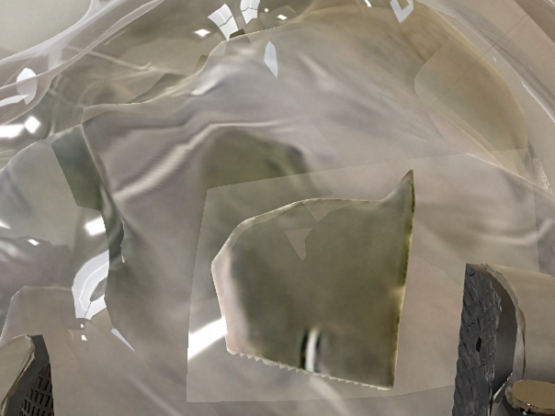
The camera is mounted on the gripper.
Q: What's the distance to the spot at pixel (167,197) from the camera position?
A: Estimated at 9.4 in.
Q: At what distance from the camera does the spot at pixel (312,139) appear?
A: It's about 9.5 in away.
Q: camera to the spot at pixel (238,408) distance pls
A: It's about 9.0 in away.
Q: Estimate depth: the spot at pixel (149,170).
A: The spot at pixel (149,170) sits about 9.3 in away.
